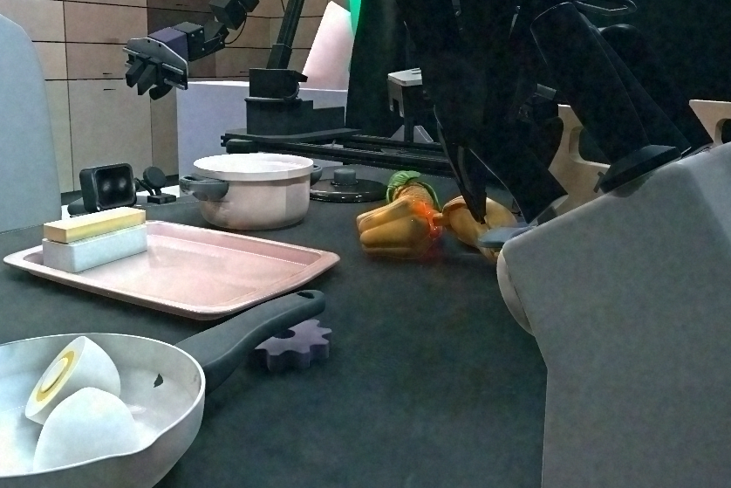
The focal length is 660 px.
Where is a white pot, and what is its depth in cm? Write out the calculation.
Position in the image: (263, 198)
Edges: (182, 191), (309, 191)
Size in pixels = 309 - 182 = 127 px
Real size ≈ 11.9 cm
Distance from the camera = focal length · real size / size in pixels = 660 · 11.9 / 127 = 61.8 cm
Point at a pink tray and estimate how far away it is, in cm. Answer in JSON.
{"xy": [179, 259], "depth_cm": 51.6}
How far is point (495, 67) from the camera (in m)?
0.204
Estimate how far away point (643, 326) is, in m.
0.185
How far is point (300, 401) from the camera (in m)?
0.315
